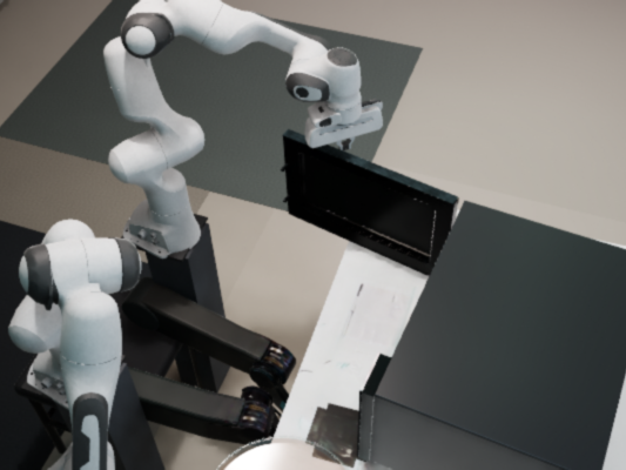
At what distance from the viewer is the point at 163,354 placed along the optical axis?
2469 mm

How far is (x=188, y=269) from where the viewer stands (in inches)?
92.57

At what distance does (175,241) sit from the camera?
229.3cm

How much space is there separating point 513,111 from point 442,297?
7.283 feet

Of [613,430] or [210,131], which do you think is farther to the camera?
[210,131]

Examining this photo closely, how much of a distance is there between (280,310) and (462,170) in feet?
3.460

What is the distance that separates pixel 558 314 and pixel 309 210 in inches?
31.75

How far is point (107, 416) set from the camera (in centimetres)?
147.6

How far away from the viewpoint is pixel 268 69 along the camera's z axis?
4.037 m

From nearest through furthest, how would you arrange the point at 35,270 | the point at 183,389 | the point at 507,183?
the point at 35,270
the point at 183,389
the point at 507,183

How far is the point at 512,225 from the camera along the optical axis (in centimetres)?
194.1

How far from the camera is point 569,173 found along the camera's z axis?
11.629ft

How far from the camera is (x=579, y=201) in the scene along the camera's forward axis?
11.280 feet

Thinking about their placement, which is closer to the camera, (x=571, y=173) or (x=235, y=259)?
(x=235, y=259)

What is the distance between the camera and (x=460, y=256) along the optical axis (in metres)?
1.881

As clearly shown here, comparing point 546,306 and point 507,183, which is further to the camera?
point 507,183

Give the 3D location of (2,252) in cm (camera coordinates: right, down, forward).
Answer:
(-125.4, 6.9, 332.1)

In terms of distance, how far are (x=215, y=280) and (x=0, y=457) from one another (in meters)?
0.968

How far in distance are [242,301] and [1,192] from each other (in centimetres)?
122.6

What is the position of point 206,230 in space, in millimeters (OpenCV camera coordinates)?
(-310, -12, 2390)

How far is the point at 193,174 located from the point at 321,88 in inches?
67.93

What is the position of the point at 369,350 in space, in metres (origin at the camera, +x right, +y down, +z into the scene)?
(0.144, 0.295, 2.103)

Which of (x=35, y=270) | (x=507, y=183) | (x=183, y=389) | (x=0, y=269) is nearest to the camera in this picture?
(x=35, y=270)
